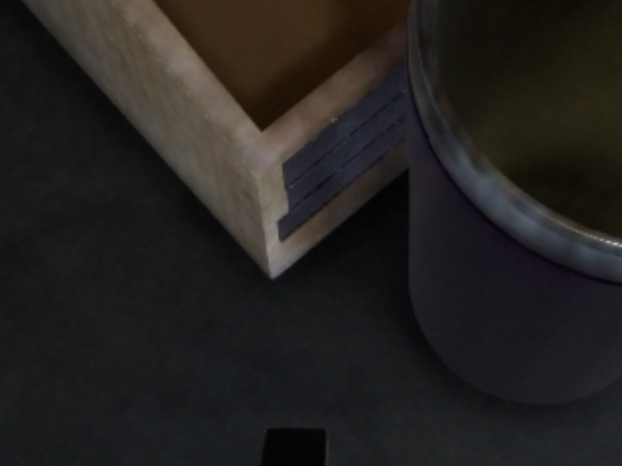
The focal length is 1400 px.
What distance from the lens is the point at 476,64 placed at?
30.1 cm

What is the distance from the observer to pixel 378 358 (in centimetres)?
37.1

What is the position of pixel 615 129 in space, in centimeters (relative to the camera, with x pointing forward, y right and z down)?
(34.2, 7.5, -2.5)

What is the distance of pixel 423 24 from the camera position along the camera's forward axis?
223 millimetres

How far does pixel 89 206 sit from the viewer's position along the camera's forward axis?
38.4 cm

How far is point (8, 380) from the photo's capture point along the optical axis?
37.0 cm

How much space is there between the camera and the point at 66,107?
1.289 ft

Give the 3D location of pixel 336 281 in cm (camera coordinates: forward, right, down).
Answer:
(37.7, 0.7, 1.3)

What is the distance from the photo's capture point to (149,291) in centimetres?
37.7

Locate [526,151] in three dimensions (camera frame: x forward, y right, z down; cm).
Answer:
(36.4, 5.6, -2.1)

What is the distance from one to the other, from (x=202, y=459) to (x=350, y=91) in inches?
4.49

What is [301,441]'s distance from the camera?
0.487 ft

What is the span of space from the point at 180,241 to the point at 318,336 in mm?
45

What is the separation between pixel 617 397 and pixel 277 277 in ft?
0.312

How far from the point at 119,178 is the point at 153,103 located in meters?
0.056

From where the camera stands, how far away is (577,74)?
324mm
